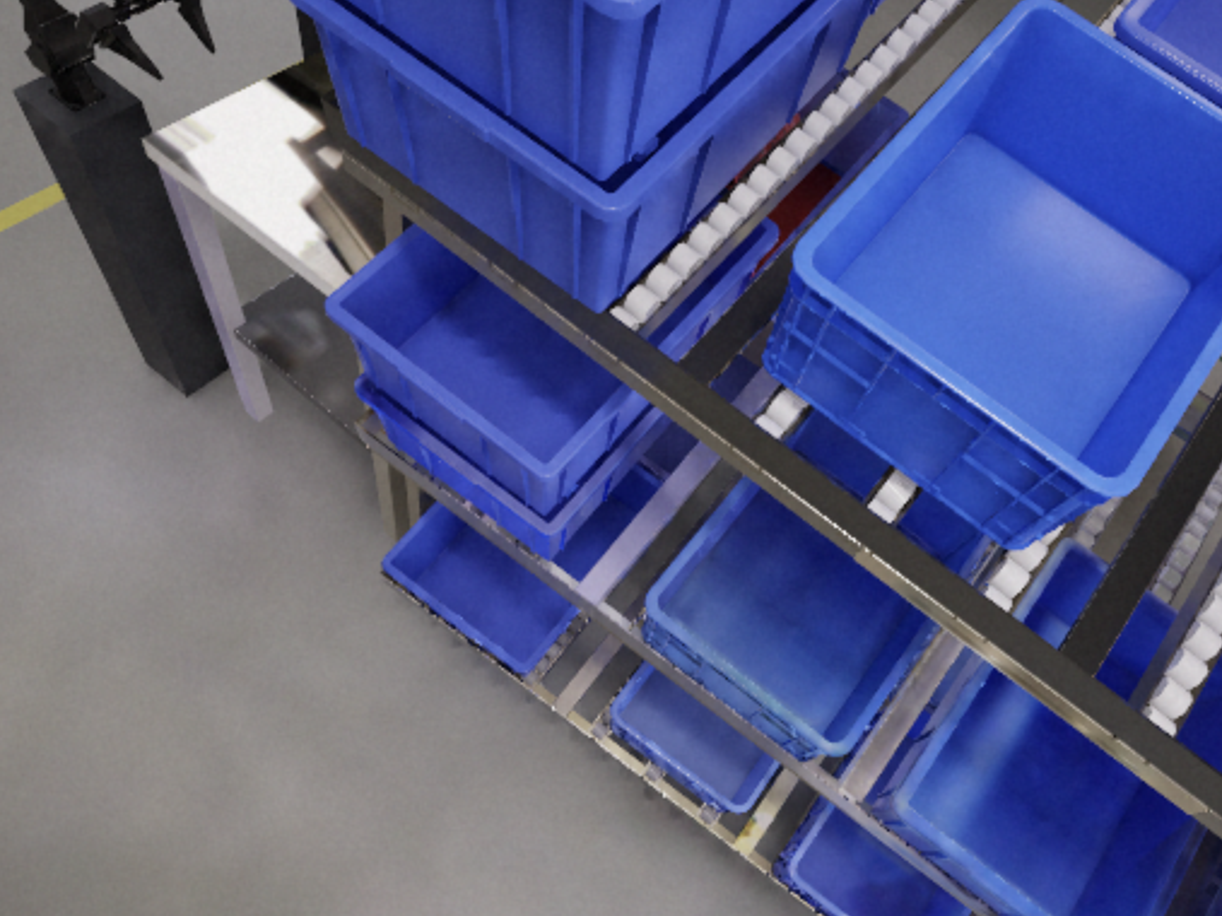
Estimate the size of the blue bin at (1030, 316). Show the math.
Actual size ≈ 46.1 cm
Opposite edges: (897, 469), (1164, 69)
Apparent size = √((1164 - 897)² + (469 - 69)²) = 481 px
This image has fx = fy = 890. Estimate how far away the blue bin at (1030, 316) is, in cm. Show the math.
Distance from the camera = focal length · actual size / apparent size = 890 · 46.1 / 481 = 85.3 cm
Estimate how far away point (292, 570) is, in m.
2.043
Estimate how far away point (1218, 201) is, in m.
0.903
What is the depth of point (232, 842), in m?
1.778
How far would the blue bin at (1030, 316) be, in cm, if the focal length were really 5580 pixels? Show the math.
Distance from the camera = focal length · actual size / apparent size = 5580 · 46.1 / 481 = 534.8 cm
